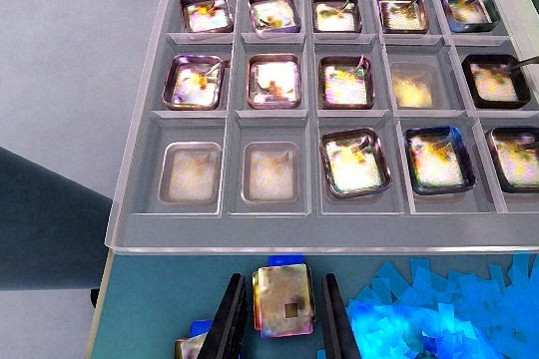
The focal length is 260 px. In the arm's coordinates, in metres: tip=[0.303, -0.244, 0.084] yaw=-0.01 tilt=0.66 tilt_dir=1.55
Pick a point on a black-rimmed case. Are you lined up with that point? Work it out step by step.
Black-rimmed case: pixel (520, 163)
Going straight down, the gripper lands at: (284, 293)
Gap right in the image ≈ 0.155 m
Gap up in the image ≈ 0.079 m
Image right, in the arm's axes = (cos(yaw), sin(yaw)) = (cos(-0.01), sin(-0.01)) = (1.000, -0.010)
Image up, in the arm's axes = (-sin(yaw), cos(yaw)) = (0.010, 1.000)
Move = gap right * image right + gap up * image up = 0.155 * (1.000, -0.010) + 0.079 * (0.010, 1.000) = (0.156, 0.077) m
Target = tip + move = (0.303, -0.244) + (0.156, 0.077) = (0.459, -0.167) m
Length of the move = sqrt(0.156^2 + 0.077^2) = 0.174 m
Lined up (within 0.02 m)? 0.174 >= 0.02, so no
